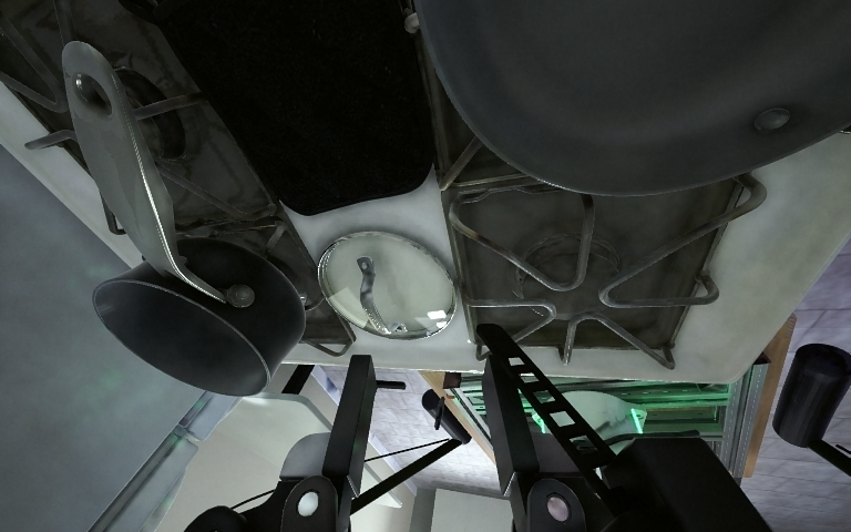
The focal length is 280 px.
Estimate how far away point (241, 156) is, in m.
0.288
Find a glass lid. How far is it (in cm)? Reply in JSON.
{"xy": [368, 288], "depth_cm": 28.7}
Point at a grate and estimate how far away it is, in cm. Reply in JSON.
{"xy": [637, 267], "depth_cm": 21.8}
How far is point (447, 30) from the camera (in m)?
0.130
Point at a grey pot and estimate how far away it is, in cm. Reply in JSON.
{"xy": [202, 296], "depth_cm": 22.4}
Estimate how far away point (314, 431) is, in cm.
117.4
